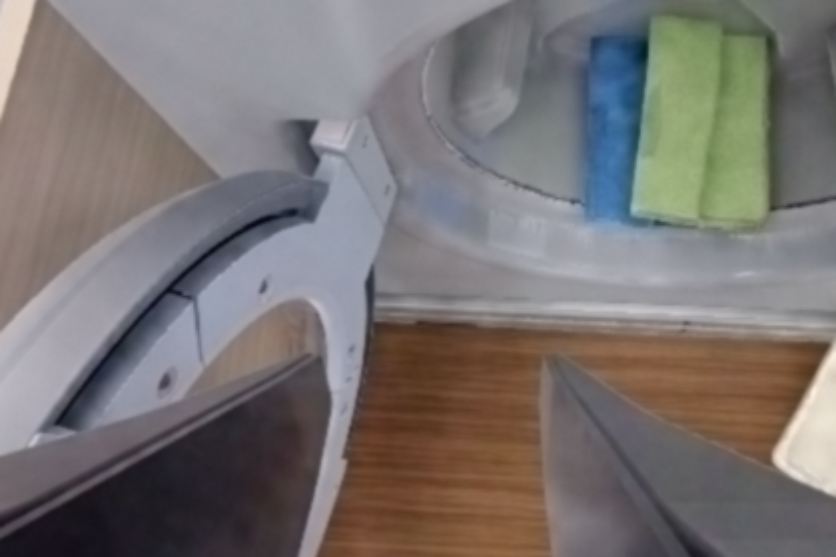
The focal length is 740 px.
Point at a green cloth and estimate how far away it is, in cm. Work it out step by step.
Position in the image: (711, 172)
Edge pixels: (698, 227), (720, 24)
Apparent span = √((720 - 698)² + (227 - 24)²) = 204 px
True span ≈ 10.3 cm
Distance from the camera = focal length · true span / apparent span = 740 · 10.3 / 204 = 37.4 cm
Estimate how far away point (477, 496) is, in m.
0.44
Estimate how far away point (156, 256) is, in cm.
15.7
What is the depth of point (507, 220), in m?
0.37
